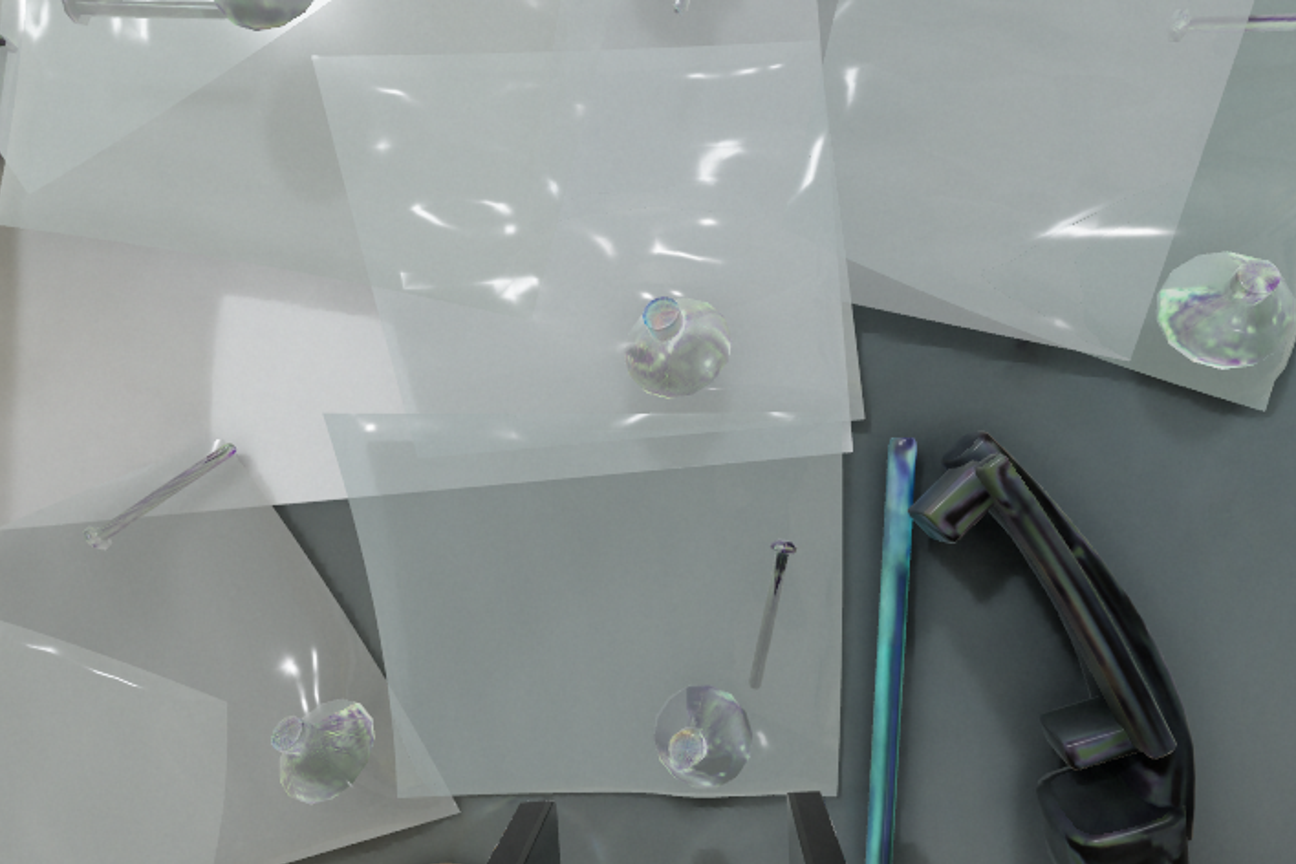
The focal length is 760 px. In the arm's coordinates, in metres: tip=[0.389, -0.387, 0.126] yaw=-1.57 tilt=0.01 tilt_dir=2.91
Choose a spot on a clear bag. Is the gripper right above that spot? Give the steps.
Clear bag: pixel (176, 778)
Going straight down, the gripper lands at: (681, 765)
Error right in the picture ≈ -0.134 m
Error up in the picture ≈ -0.003 m
Picture right, in the arm's axes = (cos(yaw), sin(yaw)) = (cos(-1.57), sin(-1.57)) = (0.001, -1.000)
Picture up, in the arm's axes = (-sin(yaw), cos(yaw)) = (1.000, 0.001)
Move = error right × picture right + error up × picture up = -0.134 × (0.001, -1.000) + (-0.003) × (1.000, 0.001) = (-0.003, 0.134) m
Goal = tip + move = (0.389, -0.387) + (-0.003, 0.134) = (0.386, -0.253) m
Length of the move = √((-0.003)² + 0.134²) = 0.134 m
Lined up (within 0.02 m)? 0.134 ≥ 0.02, so no
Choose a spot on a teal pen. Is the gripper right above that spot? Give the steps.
Teal pen: pixel (892, 539)
Going straight down, the gripper lands at: (681, 765)
Error right in the picture ≈ 0.056 m
Error up in the picture ≈ 0.054 m
Picture right, in the arm's axes = (cos(yaw), sin(yaw)) = (cos(-1.57), sin(-1.57)) = (0.001, -1.000)
Picture up, in the arm's axes = (-sin(yaw), cos(yaw)) = (1.000, 0.001)
Move = error right × picture right + error up × picture up = 0.056 × (0.001, -1.000) + 0.054 × (1.000, 0.001) = (0.054, -0.056) m
Goal = tip + move = (0.389, -0.387) + (0.054, -0.056) = (0.443, -0.443) m
Length of the move = √(0.054² + (-0.056)²) = 0.078 m
Lined up (within 0.02 m)? 0.078 ≥ 0.02, so no
